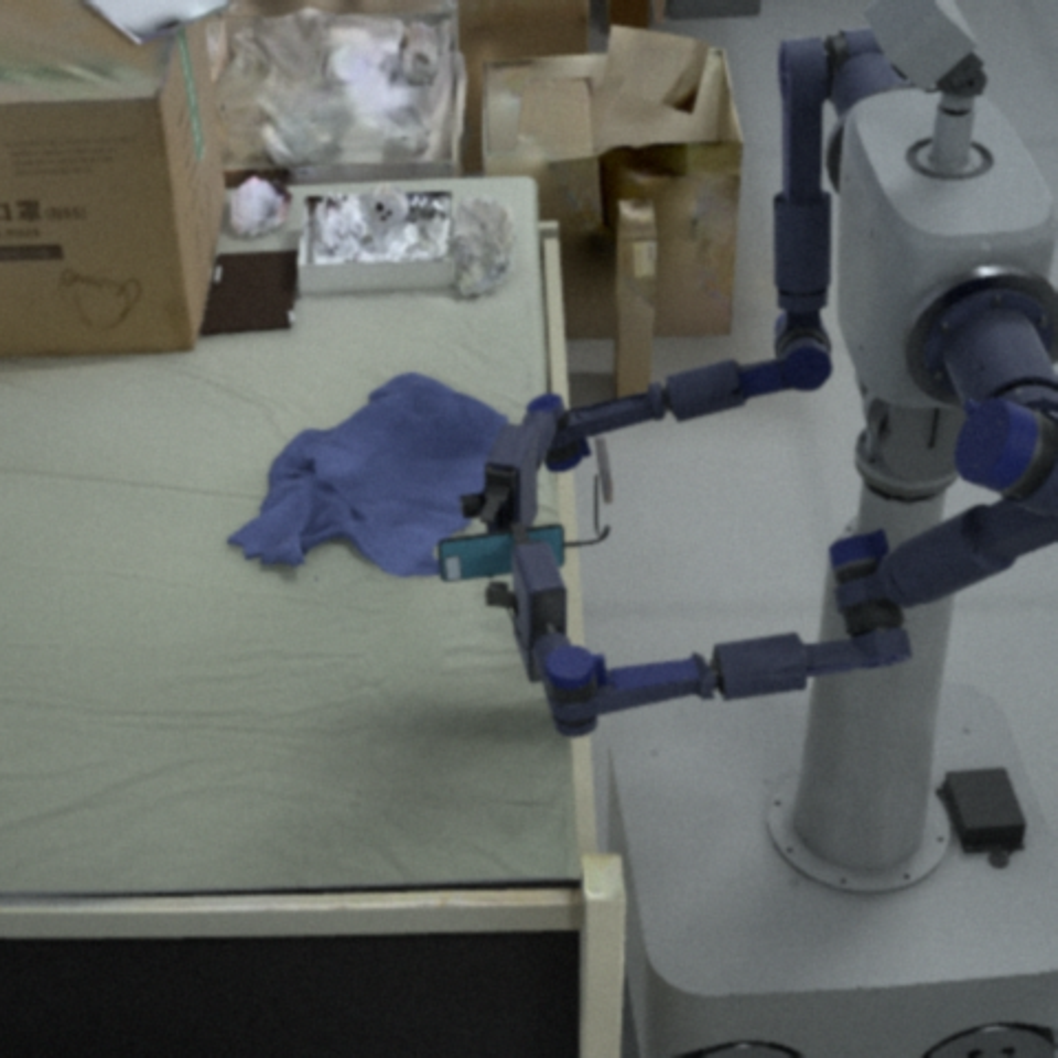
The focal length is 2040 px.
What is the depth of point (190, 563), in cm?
313.5
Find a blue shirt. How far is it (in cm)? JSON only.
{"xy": [424, 437], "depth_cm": 329.7}
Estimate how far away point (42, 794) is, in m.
2.79
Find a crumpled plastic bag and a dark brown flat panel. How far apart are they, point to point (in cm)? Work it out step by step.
Crumpled plastic bag: at (486, 263), depth ≈ 362.2 cm
Dark brown flat panel: at (258, 294), depth ≈ 368.0 cm
Difference across the image ≈ 40.9 cm
Depth difference = 368.0 - 362.2 = 5.8 cm
Distance = √(difference across the image² + depth difference²) = √(40.9² + 5.8²) = 41.3 cm
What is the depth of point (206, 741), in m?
2.85
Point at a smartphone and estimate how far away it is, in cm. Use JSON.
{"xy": [492, 549], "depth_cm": 251.3}
